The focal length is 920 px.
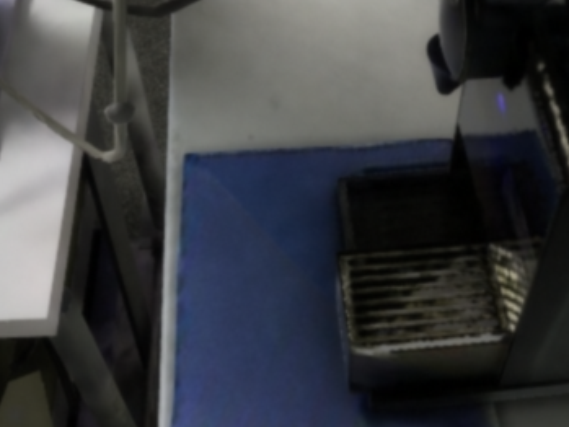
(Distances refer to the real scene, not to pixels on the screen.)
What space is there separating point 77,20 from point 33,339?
1.126 ft

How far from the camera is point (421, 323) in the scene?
510 millimetres

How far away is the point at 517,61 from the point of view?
0.43 m

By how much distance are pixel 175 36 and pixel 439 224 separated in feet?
0.90

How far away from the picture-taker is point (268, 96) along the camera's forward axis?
711 mm

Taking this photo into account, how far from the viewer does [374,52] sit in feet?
2.40

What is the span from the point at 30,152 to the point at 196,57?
22.5cm

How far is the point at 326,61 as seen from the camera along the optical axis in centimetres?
72.9

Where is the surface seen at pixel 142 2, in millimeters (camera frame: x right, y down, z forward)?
(-308, -461, 2033)

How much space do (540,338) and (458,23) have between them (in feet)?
0.59

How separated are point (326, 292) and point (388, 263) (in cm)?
8.8

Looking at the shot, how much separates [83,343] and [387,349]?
1.687ft

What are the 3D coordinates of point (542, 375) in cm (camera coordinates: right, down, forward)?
(15.4, 9.7, 54.3)

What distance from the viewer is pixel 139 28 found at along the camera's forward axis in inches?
78.37

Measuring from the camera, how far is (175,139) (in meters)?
0.69

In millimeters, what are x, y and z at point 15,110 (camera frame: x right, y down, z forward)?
(-255, -99, 903)

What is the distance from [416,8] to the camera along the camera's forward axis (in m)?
0.76

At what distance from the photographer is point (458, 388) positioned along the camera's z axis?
551mm
